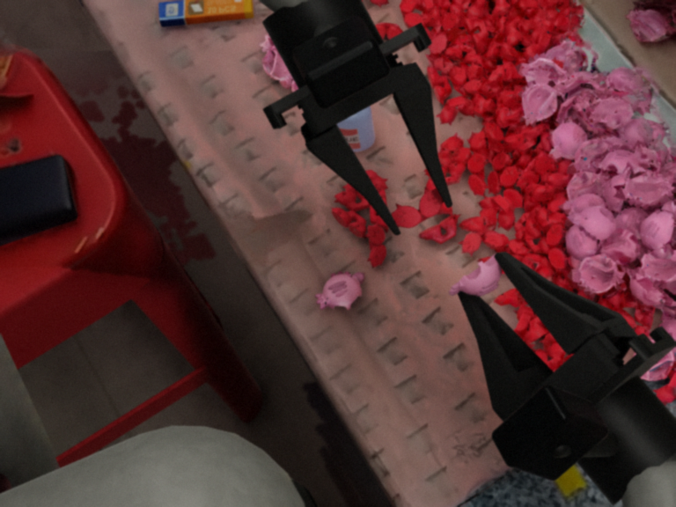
> The pink toy half shell at column 481, row 287 is how far from the camera?
794 millimetres
> The surface at column 533, row 97 is how far from the camera?
1080 millimetres
> The surface at column 351, row 309 is how far from the camera?
1048 millimetres
